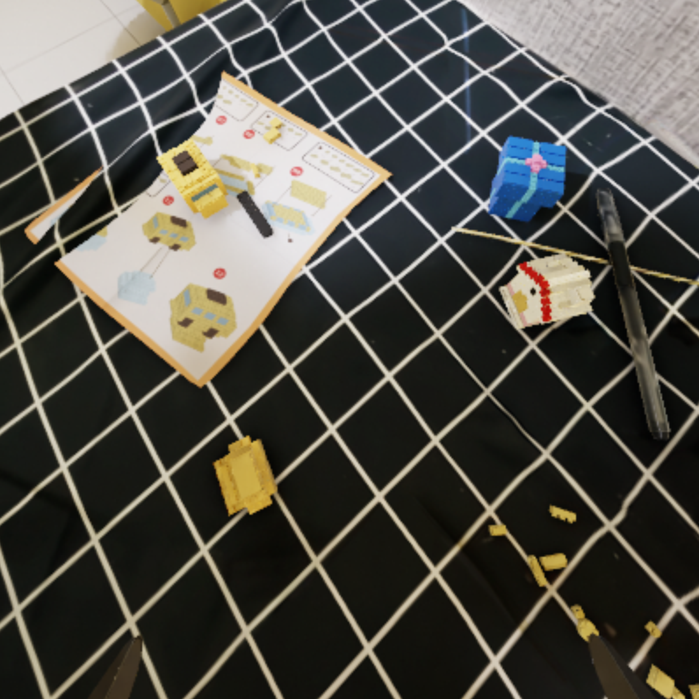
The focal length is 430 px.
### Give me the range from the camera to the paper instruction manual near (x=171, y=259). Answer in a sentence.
From the viewpoint of this photo, the paper instruction manual near (x=171, y=259) is 27.3 cm away.

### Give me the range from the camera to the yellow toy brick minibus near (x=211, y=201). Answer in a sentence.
From the viewpoint of this photo, the yellow toy brick minibus near (x=211, y=201) is 26.2 cm away.

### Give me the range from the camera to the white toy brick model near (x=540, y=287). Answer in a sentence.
From the viewpoint of this photo, the white toy brick model near (x=540, y=287) is 23.2 cm away.

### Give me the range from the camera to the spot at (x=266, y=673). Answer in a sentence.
From the viewpoint of this photo, the spot at (x=266, y=673) is 24.7 cm away.

